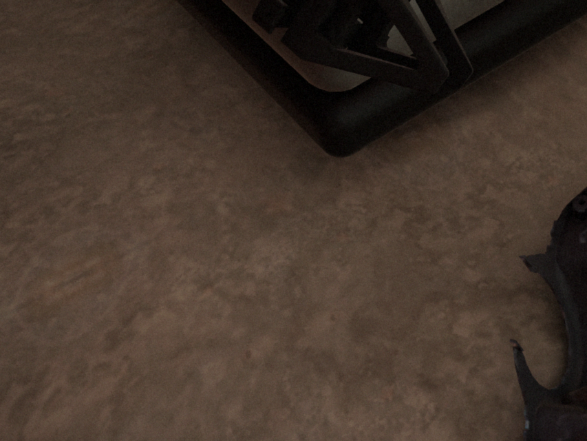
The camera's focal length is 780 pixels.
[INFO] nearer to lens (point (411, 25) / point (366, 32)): Point (411, 25).
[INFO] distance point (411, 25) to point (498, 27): 39.7 centimeters.
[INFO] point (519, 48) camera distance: 79.7 centimeters.
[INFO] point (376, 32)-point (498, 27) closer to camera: Point (376, 32).
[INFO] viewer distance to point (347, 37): 47.7 centimeters.
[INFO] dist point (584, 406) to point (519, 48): 38.6 centimeters.
